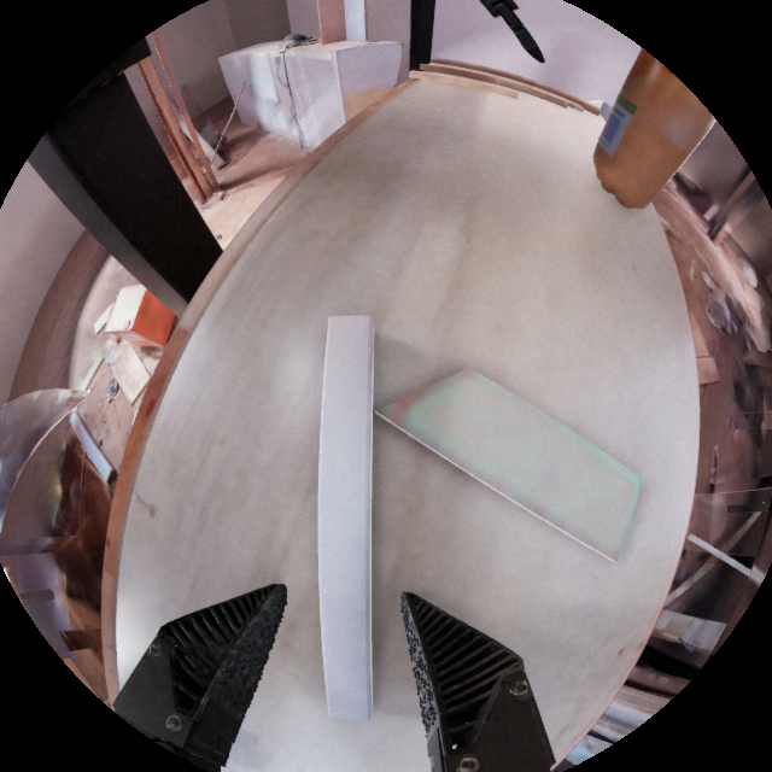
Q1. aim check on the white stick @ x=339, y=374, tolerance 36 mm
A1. No.

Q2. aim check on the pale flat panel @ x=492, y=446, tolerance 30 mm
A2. No.

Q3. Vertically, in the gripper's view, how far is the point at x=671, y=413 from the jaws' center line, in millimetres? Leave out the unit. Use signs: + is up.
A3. 55

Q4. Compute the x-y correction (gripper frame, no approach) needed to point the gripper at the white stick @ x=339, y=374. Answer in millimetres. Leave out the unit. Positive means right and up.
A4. [-4, 80]

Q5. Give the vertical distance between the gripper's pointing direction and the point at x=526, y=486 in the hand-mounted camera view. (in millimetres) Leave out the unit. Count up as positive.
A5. 29

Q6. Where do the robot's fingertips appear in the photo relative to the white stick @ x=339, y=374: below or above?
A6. Below.

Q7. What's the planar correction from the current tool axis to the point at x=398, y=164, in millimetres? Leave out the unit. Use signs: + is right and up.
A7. [27, 249]

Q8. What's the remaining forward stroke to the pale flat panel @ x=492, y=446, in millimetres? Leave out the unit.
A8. 39

